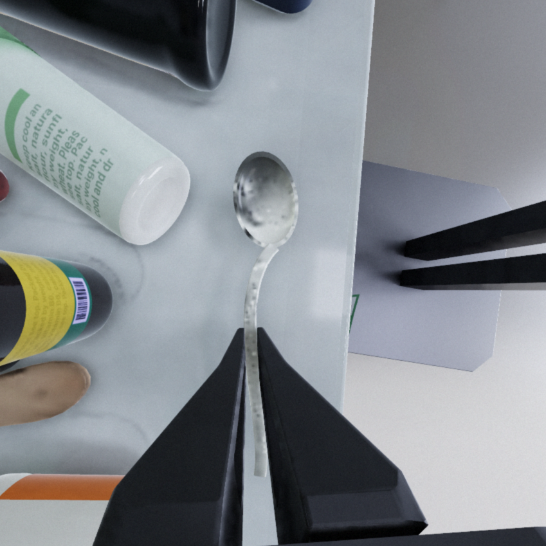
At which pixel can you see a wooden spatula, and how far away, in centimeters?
(40, 386), 11.5 centimeters

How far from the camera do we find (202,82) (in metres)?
0.132

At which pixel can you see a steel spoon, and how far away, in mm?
(258,184), 116 mm

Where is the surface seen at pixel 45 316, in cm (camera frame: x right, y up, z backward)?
(-9.6, -1.9, -8.0)

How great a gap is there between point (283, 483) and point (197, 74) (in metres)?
0.184

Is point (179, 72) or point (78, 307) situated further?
point (179, 72)

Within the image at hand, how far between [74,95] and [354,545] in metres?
0.170

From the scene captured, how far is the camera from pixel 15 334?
69 millimetres

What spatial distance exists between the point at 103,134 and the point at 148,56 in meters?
0.069

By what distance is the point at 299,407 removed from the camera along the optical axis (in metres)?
0.053

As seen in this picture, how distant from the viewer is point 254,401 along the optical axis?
106mm

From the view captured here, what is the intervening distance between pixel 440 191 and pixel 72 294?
96.4cm

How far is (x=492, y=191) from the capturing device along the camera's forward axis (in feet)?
2.670

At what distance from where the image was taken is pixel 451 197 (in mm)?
788

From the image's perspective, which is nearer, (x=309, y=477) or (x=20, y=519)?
(x=309, y=477)

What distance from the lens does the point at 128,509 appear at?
0.097 ft

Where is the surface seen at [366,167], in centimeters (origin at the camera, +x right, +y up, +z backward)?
(28.1, 32.3, -74.9)

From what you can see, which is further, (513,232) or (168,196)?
(513,232)

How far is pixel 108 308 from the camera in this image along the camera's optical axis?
12.4 centimetres
